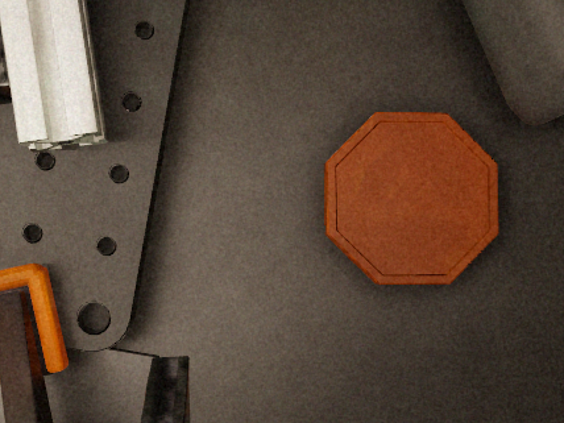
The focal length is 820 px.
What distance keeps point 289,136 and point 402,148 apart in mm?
42

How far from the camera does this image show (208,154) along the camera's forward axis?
304 millimetres

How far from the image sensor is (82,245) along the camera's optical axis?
281 mm

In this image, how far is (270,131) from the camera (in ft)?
1.006

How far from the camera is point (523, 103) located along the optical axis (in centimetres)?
28.3

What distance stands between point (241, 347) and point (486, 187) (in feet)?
0.354

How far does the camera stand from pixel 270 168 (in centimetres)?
30.6

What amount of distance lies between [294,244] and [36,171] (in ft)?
0.314

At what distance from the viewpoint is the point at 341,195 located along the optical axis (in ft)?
0.986

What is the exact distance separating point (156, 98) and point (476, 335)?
0.482 ft

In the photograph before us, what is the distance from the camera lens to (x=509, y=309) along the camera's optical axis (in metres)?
0.311

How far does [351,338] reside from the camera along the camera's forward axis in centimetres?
30.5

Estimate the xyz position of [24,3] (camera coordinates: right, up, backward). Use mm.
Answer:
(-81, 65, -259)

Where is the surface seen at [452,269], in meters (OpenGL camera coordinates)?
(0.062, -0.021, -0.302)
